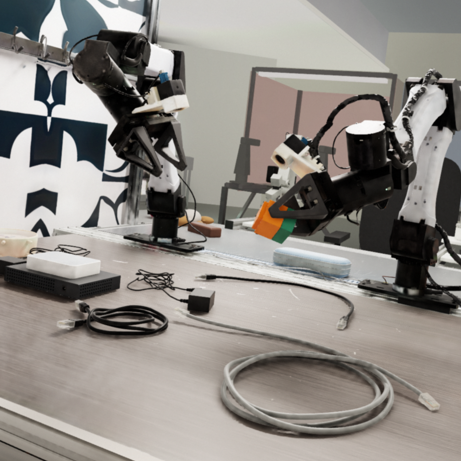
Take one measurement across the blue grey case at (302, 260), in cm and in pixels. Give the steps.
Physical size ≈ 18.3 cm
Endpoints: (273, 254), (350, 270)
Size in pixels = √((350 - 273)² + (270 - 254)²) = 79 px
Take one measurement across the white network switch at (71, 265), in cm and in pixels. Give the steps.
Physical size ≈ 11.8 cm
Endpoints: (27, 256), (99, 272)
Size in pixels = √((99 - 27)² + (272 - 256)²) = 74 px
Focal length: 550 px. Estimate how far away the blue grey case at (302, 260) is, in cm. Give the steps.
Depth = focal length · physical size / size in pixels = 550 · 18.3 / 79 = 127.4 cm
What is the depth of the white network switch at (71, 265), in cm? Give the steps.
Depth = focal length · physical size / size in pixels = 550 · 11.8 / 74 = 87.7 cm
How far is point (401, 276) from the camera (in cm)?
110.1
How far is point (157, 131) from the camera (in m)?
0.940
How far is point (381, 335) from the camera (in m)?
0.871
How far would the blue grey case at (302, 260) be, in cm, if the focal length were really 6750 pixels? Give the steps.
Depth = focal length · physical size / size in pixels = 6750 · 18.3 / 79 = 1563.6 cm
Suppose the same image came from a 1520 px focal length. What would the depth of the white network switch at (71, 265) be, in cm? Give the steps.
Depth = focal length · physical size / size in pixels = 1520 · 11.8 / 74 = 242.4 cm
